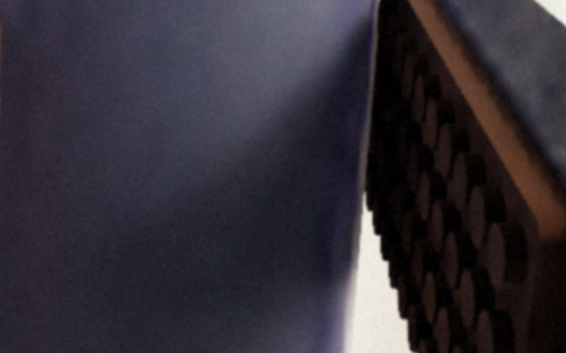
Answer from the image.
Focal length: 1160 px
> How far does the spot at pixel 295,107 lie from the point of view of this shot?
0.077 m.
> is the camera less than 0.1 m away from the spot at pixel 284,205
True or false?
True.
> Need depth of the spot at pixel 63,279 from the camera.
0.072 m.
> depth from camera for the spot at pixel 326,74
0.079 m.
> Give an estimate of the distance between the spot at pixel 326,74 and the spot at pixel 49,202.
0.021 m.
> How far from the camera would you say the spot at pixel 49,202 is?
0.073 m.
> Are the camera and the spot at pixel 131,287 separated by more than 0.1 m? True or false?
False.
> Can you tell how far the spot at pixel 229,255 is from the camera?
0.074 m.
